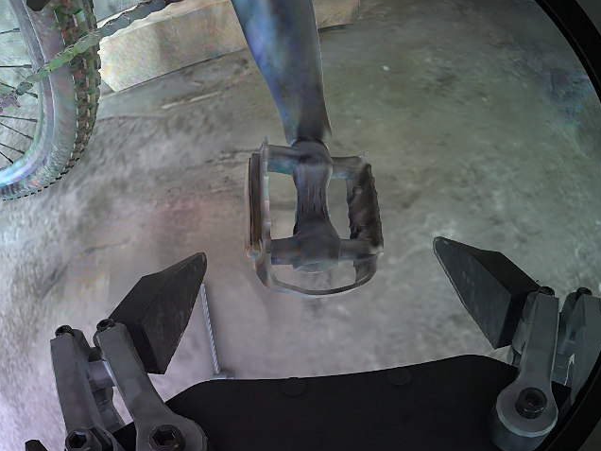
How much distance separates the camera from the bicycle at (266,35), in inches? No need to be exact. Spell it out. Five inches
Of point (168,68) and point (94,26), which has the smaller depth? Point (94,26)
please estimate depth for point (288,99)
In inches, please. No need to be exact. Spell it out. Six inches
